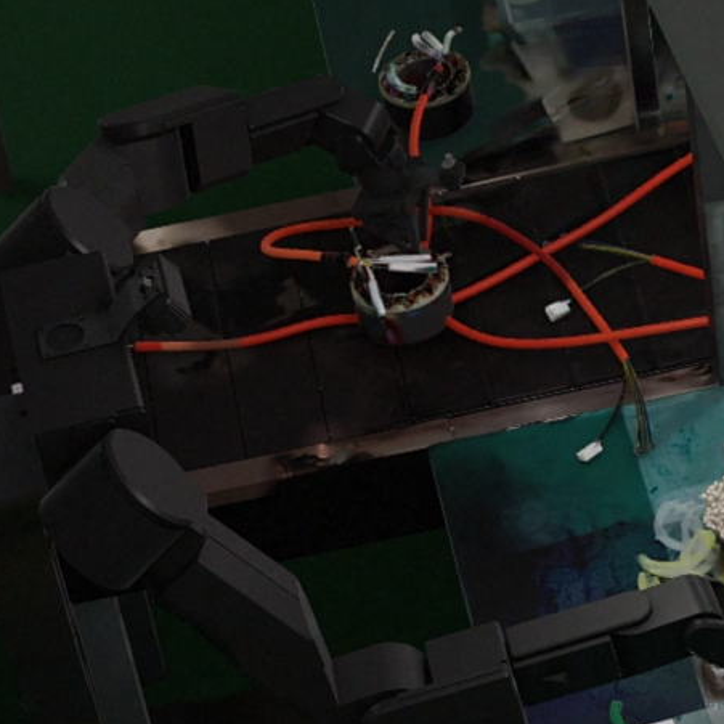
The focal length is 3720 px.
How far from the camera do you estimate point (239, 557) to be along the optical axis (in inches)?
142.92

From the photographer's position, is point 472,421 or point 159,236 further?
point 159,236

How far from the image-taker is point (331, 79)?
438.4 cm

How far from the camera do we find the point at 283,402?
14.617 feet

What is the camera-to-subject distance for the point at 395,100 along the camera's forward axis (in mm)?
4754

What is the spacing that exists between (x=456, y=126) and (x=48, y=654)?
1.16 metres

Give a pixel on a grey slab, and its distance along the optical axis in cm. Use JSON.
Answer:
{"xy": [597, 93], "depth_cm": 480.7}

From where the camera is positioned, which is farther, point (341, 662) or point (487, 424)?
point (487, 424)

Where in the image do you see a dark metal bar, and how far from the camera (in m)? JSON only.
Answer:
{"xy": [713, 244], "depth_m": 4.227}

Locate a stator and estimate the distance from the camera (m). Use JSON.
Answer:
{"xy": [392, 315], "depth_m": 4.456}

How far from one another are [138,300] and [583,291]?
0.96 m

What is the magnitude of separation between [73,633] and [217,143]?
660 millimetres

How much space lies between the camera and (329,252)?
4.46m

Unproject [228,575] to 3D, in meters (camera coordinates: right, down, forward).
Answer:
(-0.130, 0.208, 3.620)

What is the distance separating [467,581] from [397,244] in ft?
1.61

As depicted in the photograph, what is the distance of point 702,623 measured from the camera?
370.7 cm

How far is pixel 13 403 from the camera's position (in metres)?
3.84

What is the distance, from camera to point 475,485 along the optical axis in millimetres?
4299

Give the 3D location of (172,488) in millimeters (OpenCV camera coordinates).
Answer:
(-183, 123, 3600)
